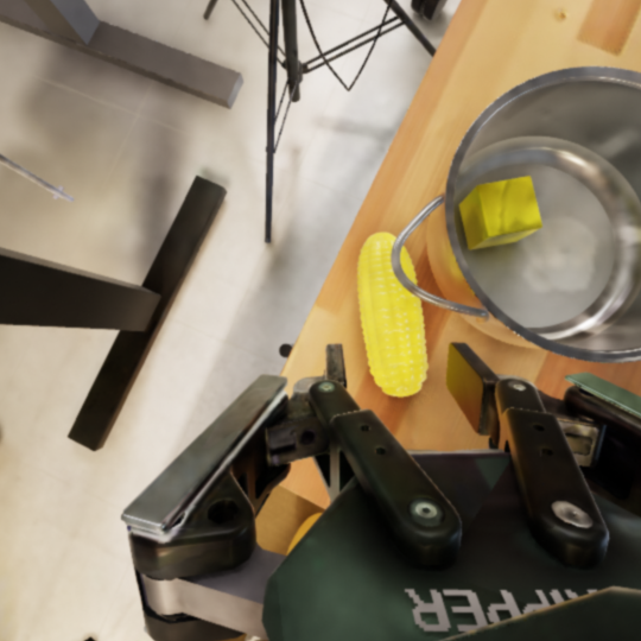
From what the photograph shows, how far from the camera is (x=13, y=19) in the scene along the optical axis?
0.84 meters

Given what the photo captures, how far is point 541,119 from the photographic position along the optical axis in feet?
0.67

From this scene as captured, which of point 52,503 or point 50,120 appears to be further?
point 50,120

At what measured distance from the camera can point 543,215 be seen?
9.04 inches

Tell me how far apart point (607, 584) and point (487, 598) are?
0.02 m

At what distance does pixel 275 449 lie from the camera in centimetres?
11.6

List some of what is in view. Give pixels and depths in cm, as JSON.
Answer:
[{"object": "yellow corn", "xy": [395, 334], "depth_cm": 19.7}]

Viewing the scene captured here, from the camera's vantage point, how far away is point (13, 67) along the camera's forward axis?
86.2cm

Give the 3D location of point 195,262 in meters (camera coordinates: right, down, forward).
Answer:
(-0.277, -0.128, 0.822)

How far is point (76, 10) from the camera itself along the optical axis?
0.77 meters

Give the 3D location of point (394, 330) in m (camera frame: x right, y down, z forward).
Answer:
(0.038, 0.005, 0.197)

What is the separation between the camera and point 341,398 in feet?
0.38

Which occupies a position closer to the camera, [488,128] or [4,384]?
[488,128]

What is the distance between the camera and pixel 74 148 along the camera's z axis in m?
0.84

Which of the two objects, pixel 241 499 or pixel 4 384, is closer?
pixel 241 499

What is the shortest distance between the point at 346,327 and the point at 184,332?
660mm

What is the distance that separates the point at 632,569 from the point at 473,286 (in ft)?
0.39

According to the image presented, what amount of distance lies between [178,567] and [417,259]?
0.20m
